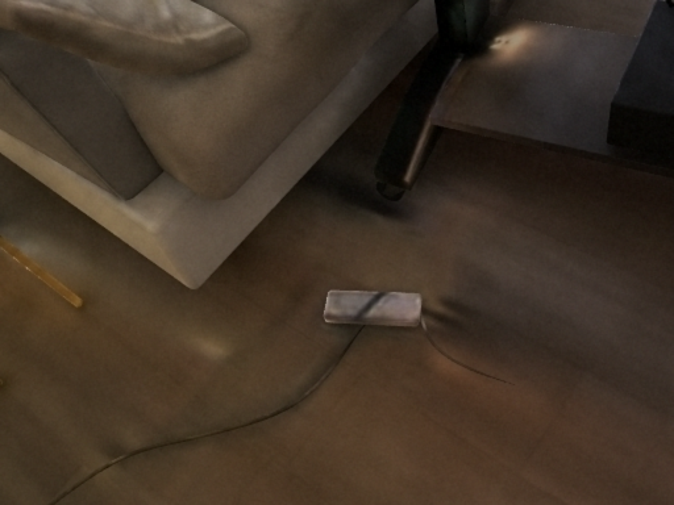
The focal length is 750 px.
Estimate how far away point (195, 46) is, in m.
1.041
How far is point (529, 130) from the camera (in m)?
1.206
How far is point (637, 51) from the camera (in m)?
1.132
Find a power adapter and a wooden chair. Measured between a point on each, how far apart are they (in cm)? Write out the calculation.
Power adapter: at (348, 300), depth ≈ 124.7 cm
Wooden chair: at (61, 291), depth ≈ 136.3 cm
Offset in the image plane ≈ 52.2 cm
Depth offset = 136.3 - 124.7 = 11.6 cm
Distance = sqrt(offset in the image plane^2 + depth offset^2) = sqrt(52.2^2 + 11.6^2) = 53.5 cm
